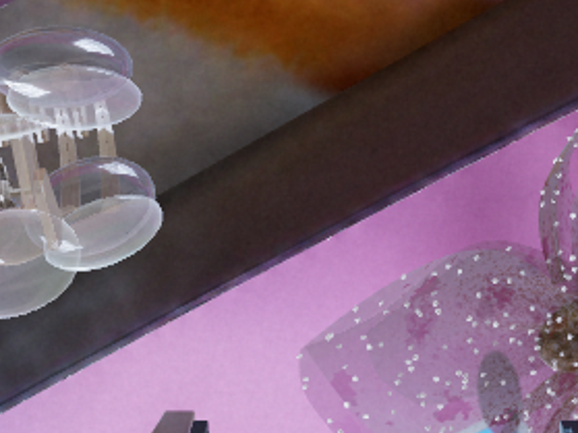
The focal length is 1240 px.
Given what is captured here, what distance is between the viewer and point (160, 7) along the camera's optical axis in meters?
0.202

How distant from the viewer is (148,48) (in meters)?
0.206

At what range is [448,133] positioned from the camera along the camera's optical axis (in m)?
0.181

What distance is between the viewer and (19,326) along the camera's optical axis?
0.208 metres

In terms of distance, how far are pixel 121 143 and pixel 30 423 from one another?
0.189 feet

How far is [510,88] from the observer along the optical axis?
0.182m

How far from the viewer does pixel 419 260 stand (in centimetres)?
22.3

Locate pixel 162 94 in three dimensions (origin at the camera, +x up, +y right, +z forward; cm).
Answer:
(2.1, -2.1, 21.1)

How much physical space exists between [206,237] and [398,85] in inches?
1.57

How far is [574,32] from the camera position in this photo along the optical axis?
0.185 metres

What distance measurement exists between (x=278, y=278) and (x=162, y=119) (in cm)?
3.5

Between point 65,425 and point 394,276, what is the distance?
2.67 inches

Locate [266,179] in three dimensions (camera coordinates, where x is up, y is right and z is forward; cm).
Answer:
(0.6, -0.4, 20.1)

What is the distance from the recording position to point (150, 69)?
0.208 meters

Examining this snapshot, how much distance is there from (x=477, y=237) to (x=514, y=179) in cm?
1.3

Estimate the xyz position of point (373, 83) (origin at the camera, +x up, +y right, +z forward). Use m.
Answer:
(0.022, 0.014, 0.207)

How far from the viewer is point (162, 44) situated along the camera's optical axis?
0.206 metres

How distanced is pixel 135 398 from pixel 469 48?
3.58 inches
